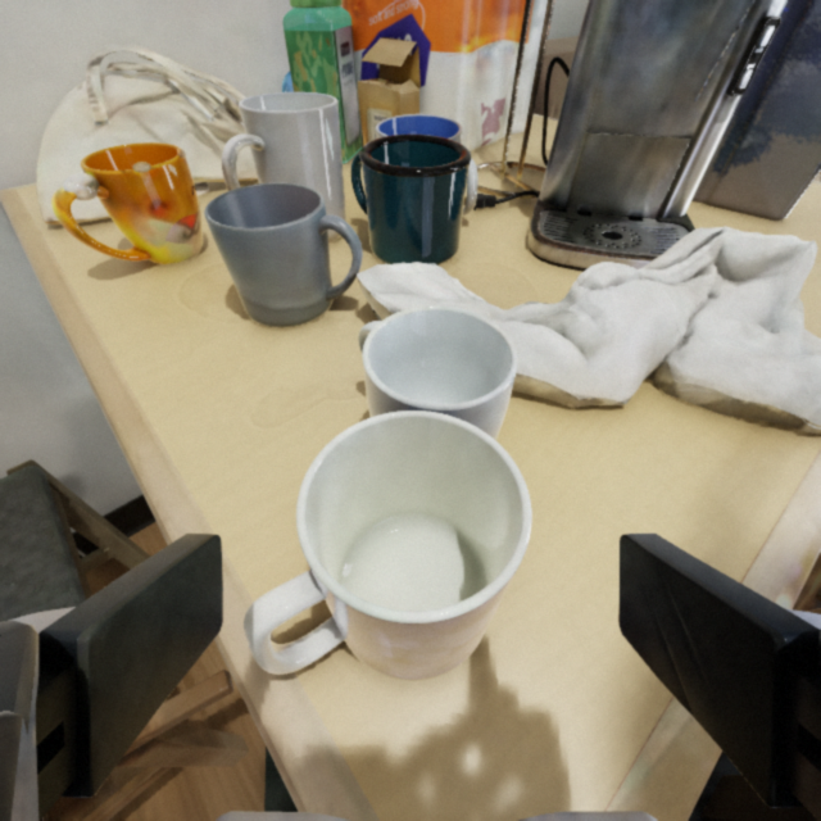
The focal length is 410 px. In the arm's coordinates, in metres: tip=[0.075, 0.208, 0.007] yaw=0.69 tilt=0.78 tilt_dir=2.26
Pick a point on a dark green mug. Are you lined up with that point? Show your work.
Dark green mug: pixel (426, 230)
Going straight down, the gripper lands at: (414, 654)
Error right in the image ≈ 0.014 m
Error up in the image ≈ 0.347 m
Image right, in the arm's axes = (cos(yaw), sin(yaw)) = (cos(0.69), sin(0.69)) = (0.771, 0.637)
Image up, in the arm's axes = (-sin(yaw), cos(yaw)) = (-0.637, 0.771)
Move = error right · image right + error up · image up = 0.014 · (0.771, 0.637) + 0.347 · (-0.637, 0.771) = (-0.210, 0.276) m
New position = tip + move = (0.075, 0.208) + (-0.210, 0.276) = (-0.135, 0.484) m
Distance to move = √((-0.210)² + 0.276²) = 0.347 m
Lined up (within 0.02 m)? 0.347 ≥ 0.02, so no
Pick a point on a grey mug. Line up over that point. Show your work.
Grey mug: pixel (280, 287)
Going straight down, the gripper lands at: (414, 654)
Error right in the image ≈ -0.103 m
Error up in the image ≈ 0.243 m
Image right, in the arm's axes = (cos(yaw), sin(yaw)) = (cos(0.69), sin(0.69)) = (0.771, 0.637)
Image up, in the arm's axes = (-sin(yaw), cos(yaw)) = (-0.637, 0.771)
Move = error right · image right + error up · image up = -0.103 · (0.771, 0.637) + 0.243 · (-0.637, 0.771) = (-0.234, 0.122) m
New position = tip + move = (0.075, 0.208) + (-0.234, 0.122) = (-0.159, 0.330) m
Distance to move = √((-0.234)² + 0.122²) = 0.264 m
Lined up already (within 0.02 m)? 0.264 ≥ 0.02, so no
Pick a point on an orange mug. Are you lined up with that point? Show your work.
Orange mug: pixel (166, 220)
Going straight down, the gripper lands at: (414, 654)
Error right in the image ≈ -0.232 m
Error up in the image ≈ 0.349 m
Image right, in the arm's axes = (cos(yaw), sin(yaw)) = (cos(0.69), sin(0.69)) = (0.771, 0.637)
Image up, in the arm's axes = (-sin(yaw), cos(yaw)) = (-0.637, 0.771)
Move = error right · image right + error up · image up = -0.232 · (0.771, 0.637) + 0.349 · (-0.637, 0.771) = (-0.401, 0.121) m
New position = tip + move = (0.075, 0.208) + (-0.401, 0.121) = (-0.326, 0.329) m
Distance to move = √((-0.401)² + 0.121²) = 0.419 m
Lined up (within 0.02 m)? 0.419 ≥ 0.02, so no
